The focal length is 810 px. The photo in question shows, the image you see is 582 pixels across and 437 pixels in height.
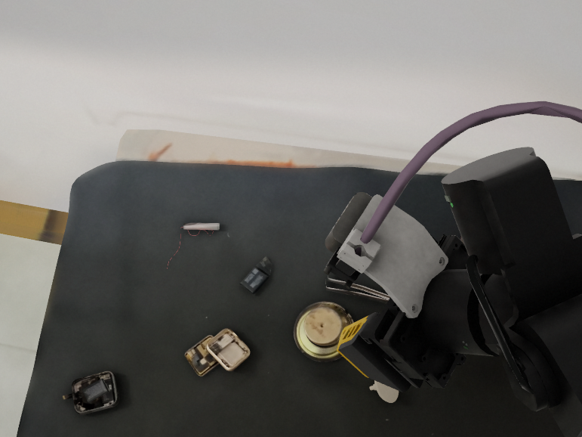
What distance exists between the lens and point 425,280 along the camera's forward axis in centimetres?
54.6

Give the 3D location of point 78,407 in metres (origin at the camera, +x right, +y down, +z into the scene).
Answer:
(-0.220, 0.196, 0.847)

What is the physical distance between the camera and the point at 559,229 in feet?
1.46

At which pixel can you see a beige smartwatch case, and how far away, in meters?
[226, 343], 0.860 meters

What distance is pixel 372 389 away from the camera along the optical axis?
2.728ft

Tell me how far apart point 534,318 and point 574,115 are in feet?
0.40

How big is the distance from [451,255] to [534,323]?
0.533ft

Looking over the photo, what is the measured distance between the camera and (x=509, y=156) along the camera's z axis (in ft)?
1.57

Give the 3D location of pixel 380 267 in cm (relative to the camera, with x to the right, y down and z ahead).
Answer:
(5.9, 3.2, 53.2)

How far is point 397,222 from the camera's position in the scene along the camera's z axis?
54.5 cm

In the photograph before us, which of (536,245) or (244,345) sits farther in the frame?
(244,345)

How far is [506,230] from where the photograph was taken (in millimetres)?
440

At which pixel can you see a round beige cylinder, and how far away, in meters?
(321,347), 0.842 meters

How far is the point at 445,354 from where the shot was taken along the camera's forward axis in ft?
1.84

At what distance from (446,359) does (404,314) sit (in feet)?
0.17

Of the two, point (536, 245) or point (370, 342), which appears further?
point (370, 342)

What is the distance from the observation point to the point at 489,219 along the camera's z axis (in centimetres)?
45.6

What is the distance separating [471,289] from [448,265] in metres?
0.06

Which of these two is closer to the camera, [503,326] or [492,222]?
[503,326]
